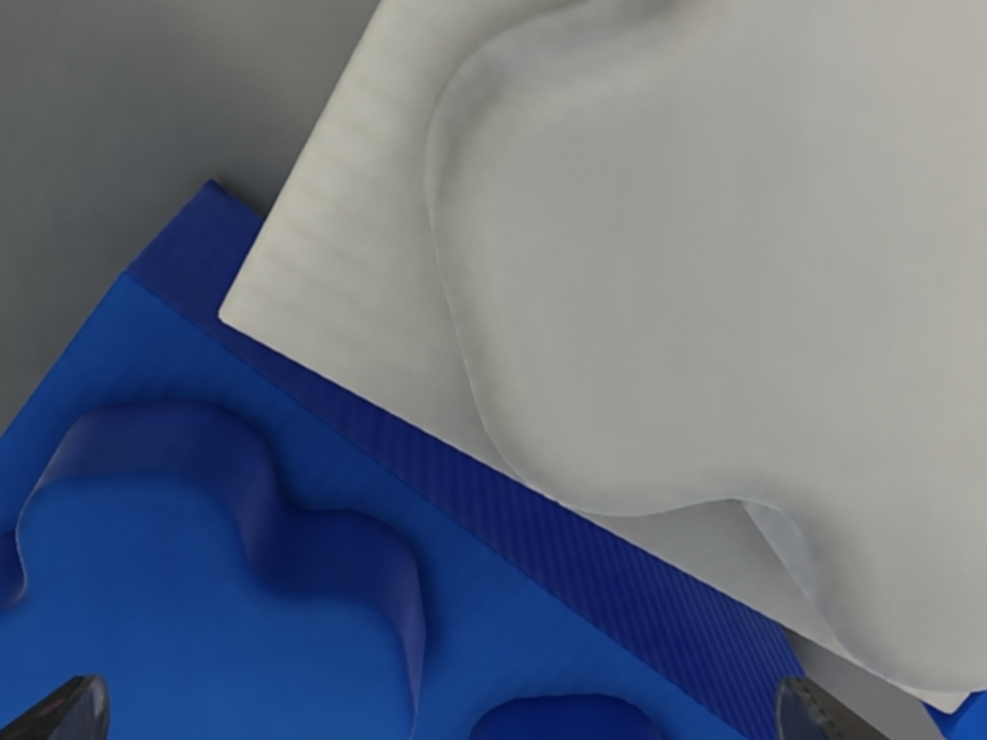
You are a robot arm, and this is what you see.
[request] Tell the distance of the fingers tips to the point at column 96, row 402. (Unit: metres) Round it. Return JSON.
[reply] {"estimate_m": 0.25}
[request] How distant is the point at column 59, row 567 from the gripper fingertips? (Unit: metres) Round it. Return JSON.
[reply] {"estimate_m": 0.21}
